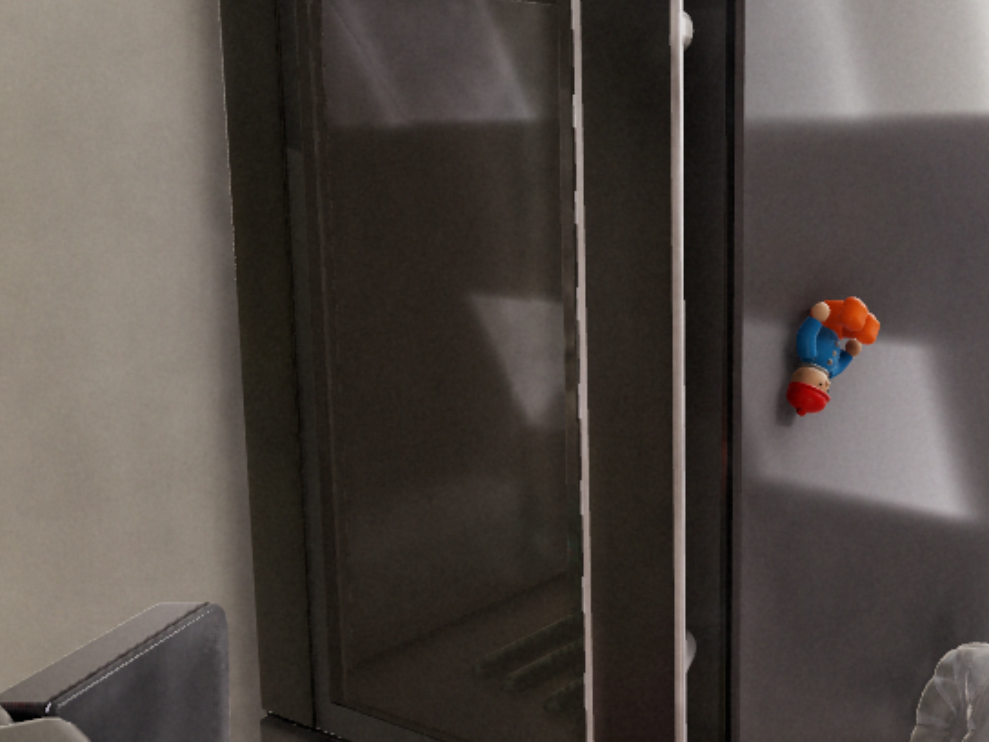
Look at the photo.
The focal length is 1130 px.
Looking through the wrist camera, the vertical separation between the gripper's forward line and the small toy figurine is 1.0 inches up.
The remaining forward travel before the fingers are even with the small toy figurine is 5.8 inches.
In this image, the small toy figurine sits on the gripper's right.
